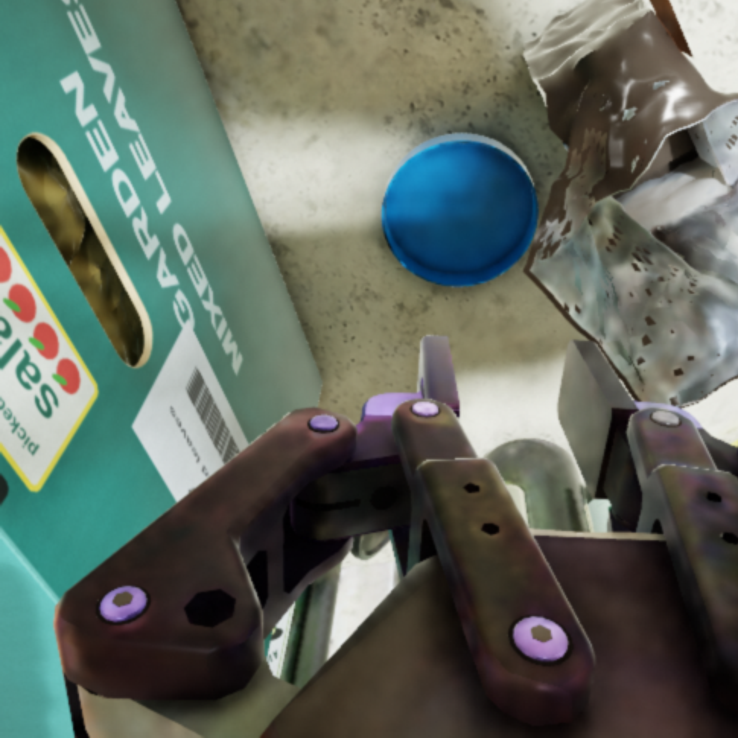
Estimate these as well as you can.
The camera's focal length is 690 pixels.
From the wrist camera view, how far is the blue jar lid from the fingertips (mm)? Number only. 274
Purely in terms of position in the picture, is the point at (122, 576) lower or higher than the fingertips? lower
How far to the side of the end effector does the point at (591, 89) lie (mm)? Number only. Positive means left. -54
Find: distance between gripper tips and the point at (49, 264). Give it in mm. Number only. 158
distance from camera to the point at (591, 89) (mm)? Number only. 285
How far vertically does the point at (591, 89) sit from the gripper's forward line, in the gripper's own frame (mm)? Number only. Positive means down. -58
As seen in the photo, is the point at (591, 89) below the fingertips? no
